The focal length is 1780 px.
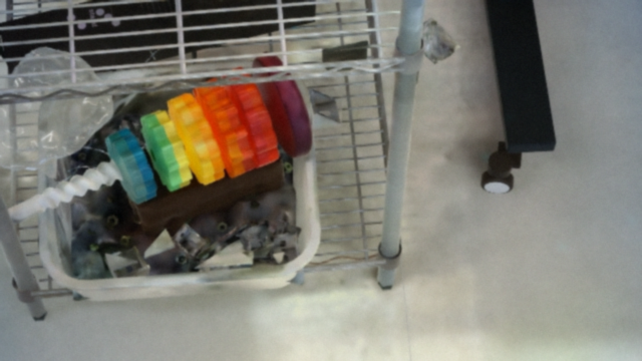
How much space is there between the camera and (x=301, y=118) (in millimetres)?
2300

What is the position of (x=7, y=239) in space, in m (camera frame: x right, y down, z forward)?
(-0.398, 0.075, 2.264)

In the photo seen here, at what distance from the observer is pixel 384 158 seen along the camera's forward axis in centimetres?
254.3

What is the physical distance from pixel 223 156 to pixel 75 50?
296mm

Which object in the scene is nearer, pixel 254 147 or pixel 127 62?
pixel 254 147

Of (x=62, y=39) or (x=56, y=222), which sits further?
(x=56, y=222)

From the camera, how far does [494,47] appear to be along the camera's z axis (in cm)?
263.5

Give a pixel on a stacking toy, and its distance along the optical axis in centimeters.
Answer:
(250,123), 228.6 centimeters

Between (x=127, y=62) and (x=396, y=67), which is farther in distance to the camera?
(x=127, y=62)

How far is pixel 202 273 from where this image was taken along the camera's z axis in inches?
91.10

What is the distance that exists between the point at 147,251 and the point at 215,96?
0.723 feet

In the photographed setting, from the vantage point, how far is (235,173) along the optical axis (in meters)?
2.327

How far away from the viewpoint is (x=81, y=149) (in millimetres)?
2488

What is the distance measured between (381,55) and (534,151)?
0.714 metres

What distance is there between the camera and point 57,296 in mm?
2460

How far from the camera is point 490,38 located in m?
2.662

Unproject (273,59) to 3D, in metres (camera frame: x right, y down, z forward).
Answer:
(-0.062, -0.157, 2.321)

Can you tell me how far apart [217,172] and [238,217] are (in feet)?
0.440
